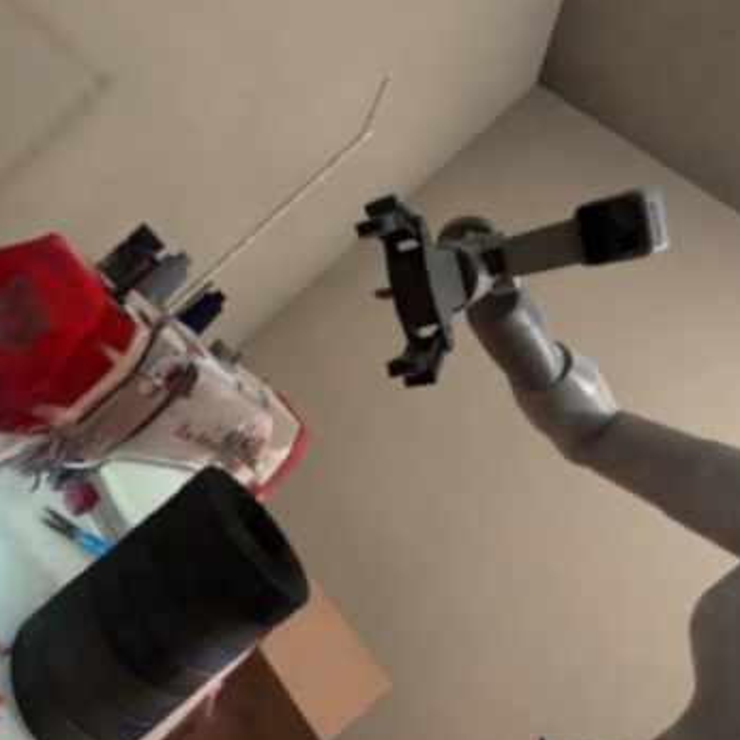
Prompt: Is the black tape roll at 74,653 further away from the camera than the spot at pixel 715,513?
Response: No

Prompt: In this picture, how far from the camera is the spot at pixel 717,635? Reply in plain English.
Response: The camera is separated from the spot at pixel 717,635 by 31.0 centimeters.

Prompt: Looking at this photo, is the spot at pixel 230,397 farther from the camera than the spot at pixel 11,460?
Response: Yes

Prompt: What's farther from the viewpoint: the spot at pixel 382,202 or the spot at pixel 629,211? Reply in plain English.
Response: Of the spot at pixel 382,202 and the spot at pixel 629,211, the one farther from the camera is the spot at pixel 629,211.

Prompt: Tell me the distance between the spot at pixel 629,211 and the black tape roll at 74,653. Reply in plain English.
Response: Straight-line distance, the spot at pixel 629,211 to the black tape roll at 74,653: 43.7 centimeters.

Prompt: quick q: the spot at pixel 631,249 under 20 centimeters from the cam?
Response: No

Prompt: how far is the spot at pixel 382,202 from the spot at pixel 717,635 in real life
Reply in plain English.
Response: Taking depth into account, the spot at pixel 717,635 and the spot at pixel 382,202 are 28.1 centimeters apart.

